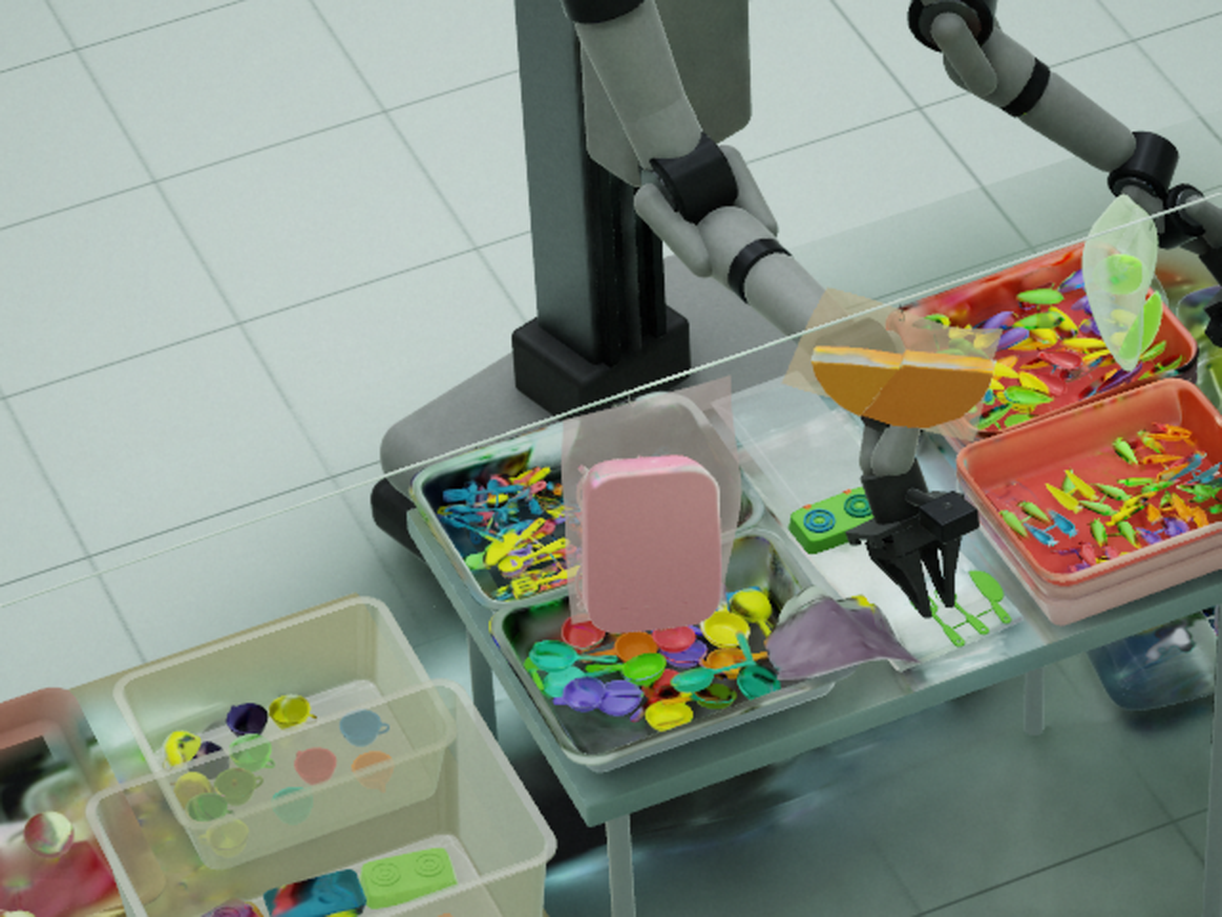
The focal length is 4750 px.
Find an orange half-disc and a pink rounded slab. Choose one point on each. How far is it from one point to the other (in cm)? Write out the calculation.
Orange half-disc: at (913, 360), depth ≈ 421.8 cm
Pink rounded slab: at (623, 522), depth ≈ 417.8 cm
Offset in the image plane ≈ 29.5 cm
Depth offset = 421.8 - 417.8 = 4.0 cm
Distance = √(offset in the image plane² + depth offset²) = √(29.5² + 4.0²) = 29.8 cm
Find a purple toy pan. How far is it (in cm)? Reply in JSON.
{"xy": [587, 694], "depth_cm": 442.6}
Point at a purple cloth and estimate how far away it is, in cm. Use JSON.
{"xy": [858, 623], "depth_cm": 444.4}
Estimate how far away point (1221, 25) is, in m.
6.00
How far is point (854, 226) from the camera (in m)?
5.74
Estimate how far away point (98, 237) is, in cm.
579.3
